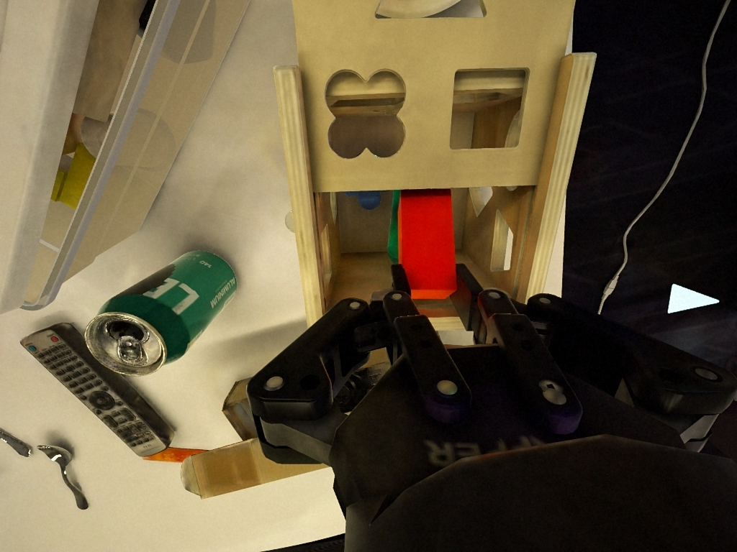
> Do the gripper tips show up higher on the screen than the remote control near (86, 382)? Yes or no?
Yes.
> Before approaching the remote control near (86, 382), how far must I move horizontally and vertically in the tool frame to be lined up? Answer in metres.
left by 0.365 / down by 0.187
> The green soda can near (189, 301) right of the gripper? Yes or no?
No.
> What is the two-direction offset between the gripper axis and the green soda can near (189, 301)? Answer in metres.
left by 0.175 / down by 0.043
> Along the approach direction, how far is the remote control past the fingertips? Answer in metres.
0.111
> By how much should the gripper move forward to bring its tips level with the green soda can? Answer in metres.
0.050
